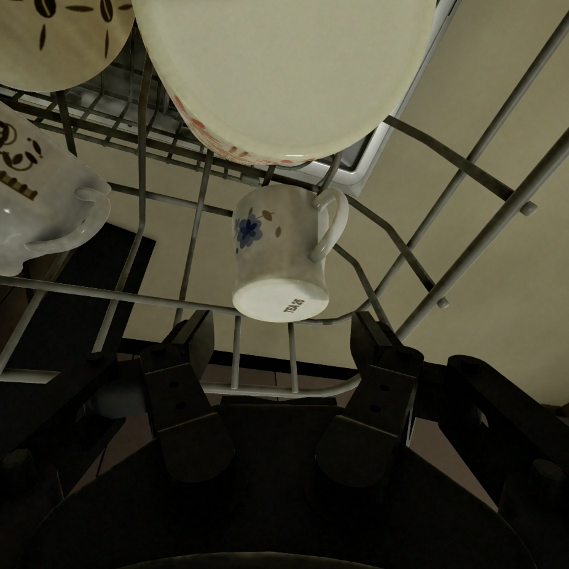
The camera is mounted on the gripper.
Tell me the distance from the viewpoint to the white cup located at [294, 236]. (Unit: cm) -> about 17.1 cm
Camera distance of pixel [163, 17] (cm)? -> about 7.3 cm
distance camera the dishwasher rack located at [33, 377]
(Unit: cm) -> about 14.5 cm
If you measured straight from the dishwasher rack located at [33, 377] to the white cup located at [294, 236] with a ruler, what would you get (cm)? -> about 14.3 cm
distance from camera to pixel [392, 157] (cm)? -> about 72.2 cm
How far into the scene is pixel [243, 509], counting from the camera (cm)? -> about 5.6 cm
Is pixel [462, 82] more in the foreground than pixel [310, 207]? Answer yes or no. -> no
